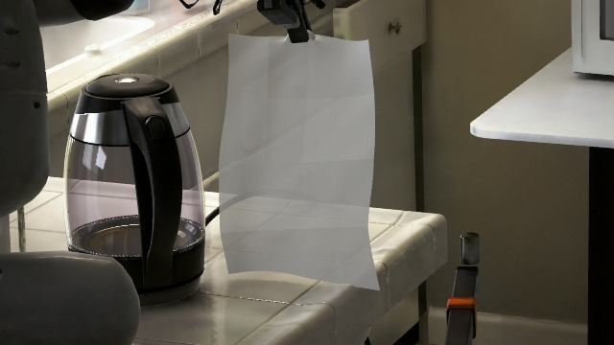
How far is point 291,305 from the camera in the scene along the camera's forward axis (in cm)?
268.9

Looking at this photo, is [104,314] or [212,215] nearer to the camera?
[104,314]

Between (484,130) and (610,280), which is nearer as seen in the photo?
(484,130)

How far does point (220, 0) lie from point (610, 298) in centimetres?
204.8

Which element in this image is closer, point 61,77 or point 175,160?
point 175,160

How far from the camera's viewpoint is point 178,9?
4218 millimetres

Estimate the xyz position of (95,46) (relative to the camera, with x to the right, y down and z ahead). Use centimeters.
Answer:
(-34.2, -20.4, 390.9)

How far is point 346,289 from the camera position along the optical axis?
107.07 inches

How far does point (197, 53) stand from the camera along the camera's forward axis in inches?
159.80

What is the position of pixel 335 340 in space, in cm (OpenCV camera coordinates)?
(3.1, 18.7, 268.1)

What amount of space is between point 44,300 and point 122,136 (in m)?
0.582

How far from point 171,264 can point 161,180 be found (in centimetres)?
13.1

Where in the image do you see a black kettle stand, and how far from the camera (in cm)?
[186,289], 271.5 cm

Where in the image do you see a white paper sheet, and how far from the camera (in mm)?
[301, 168], 2757 mm

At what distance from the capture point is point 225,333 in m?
2.605

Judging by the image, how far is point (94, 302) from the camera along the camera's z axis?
6.854ft

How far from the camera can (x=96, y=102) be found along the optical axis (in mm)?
2657

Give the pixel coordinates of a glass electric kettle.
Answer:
[152,202]

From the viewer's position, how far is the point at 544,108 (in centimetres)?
426.6

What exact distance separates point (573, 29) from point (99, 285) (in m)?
2.450
